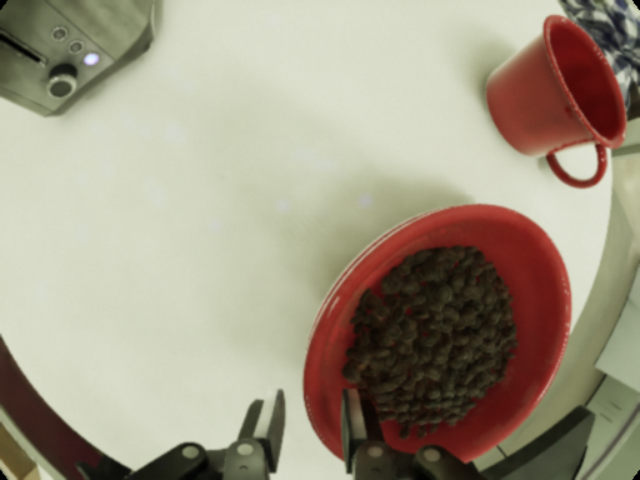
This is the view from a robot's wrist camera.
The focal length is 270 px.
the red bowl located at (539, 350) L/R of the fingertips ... right
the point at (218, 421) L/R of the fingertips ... left
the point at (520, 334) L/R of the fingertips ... right
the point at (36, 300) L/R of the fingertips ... left
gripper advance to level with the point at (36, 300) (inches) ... 2
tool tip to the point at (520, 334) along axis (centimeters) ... 3
